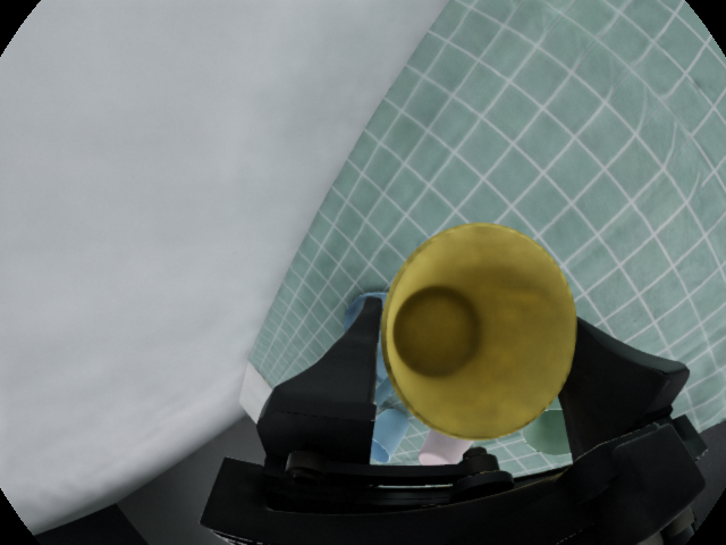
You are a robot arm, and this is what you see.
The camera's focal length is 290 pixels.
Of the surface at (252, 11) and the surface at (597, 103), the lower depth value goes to the surface at (252, 11).
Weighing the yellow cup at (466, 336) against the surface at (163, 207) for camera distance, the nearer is the yellow cup at (466, 336).
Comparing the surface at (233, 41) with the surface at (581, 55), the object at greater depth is the surface at (581, 55).
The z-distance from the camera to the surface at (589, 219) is 21 cm.
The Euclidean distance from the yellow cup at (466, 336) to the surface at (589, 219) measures 17 cm.
